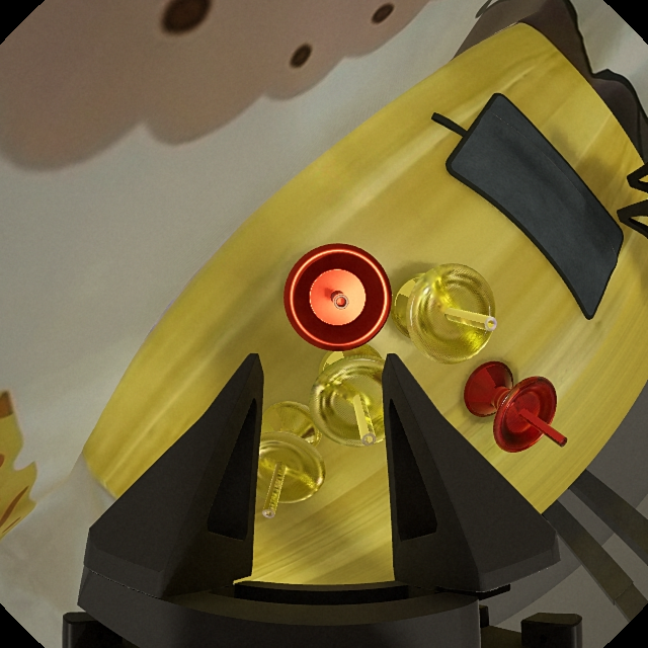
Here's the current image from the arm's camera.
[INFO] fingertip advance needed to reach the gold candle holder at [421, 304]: 88 mm
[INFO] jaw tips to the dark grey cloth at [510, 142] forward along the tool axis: 244 mm
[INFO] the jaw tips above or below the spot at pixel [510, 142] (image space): below
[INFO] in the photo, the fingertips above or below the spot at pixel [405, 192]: below
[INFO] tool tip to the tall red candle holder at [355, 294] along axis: 95 mm
